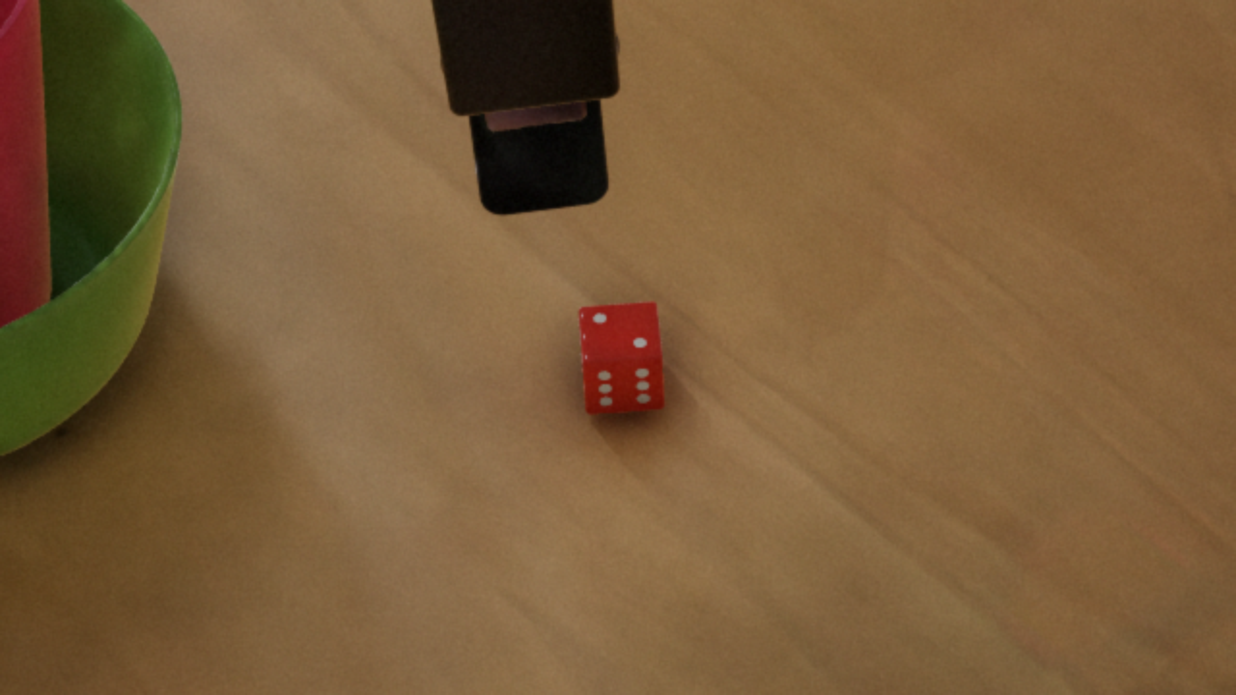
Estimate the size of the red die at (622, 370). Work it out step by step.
Actual span ≈ 2.1 cm
Edges: (618, 304), (625, 411)
Span in the image = √((625 − 618)² + (411 − 304)²) = 107 px
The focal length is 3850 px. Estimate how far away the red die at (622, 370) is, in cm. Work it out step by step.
Depth = focal length × actual span ÷ span in the image = 3850 × 2.1 ÷ 107 = 75.6 cm
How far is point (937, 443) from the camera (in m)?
0.732
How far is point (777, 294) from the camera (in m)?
0.761
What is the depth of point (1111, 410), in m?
0.736
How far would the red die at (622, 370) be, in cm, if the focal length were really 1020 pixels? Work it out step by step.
Depth = focal length × actual span ÷ span in the image = 1020 × 2.1 ÷ 107 = 20.0 cm
